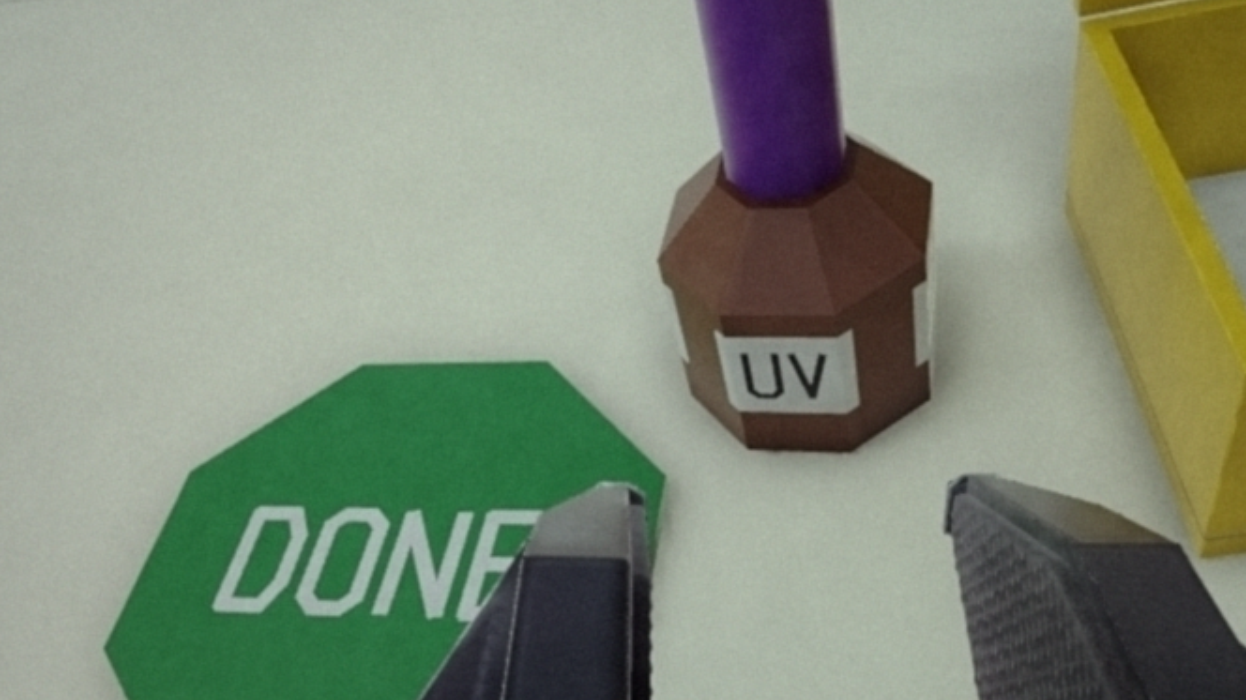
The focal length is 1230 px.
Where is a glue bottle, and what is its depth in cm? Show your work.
Pixel: (744, 297)
Endpoints: (666, 296), (936, 289)
Size in the image = √((936 − 666)² + (296 − 289)²) = 270 px
Real size ≈ 4.4 cm
Distance from the camera = focal length × real size ÷ size in the image = 1230 × 4.4 ÷ 270 = 20.0 cm
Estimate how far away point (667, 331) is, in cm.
24.4
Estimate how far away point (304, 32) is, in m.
0.349
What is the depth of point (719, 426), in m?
0.225
